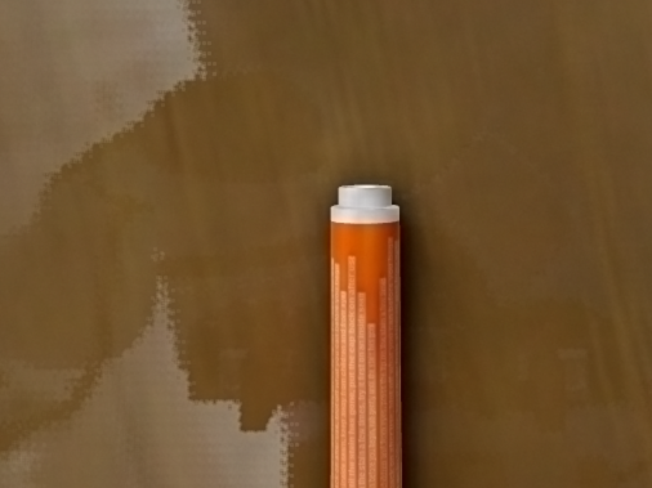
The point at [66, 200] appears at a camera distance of 25 cm.
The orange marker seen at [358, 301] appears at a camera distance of 23 cm.
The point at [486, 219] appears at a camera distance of 24 cm.
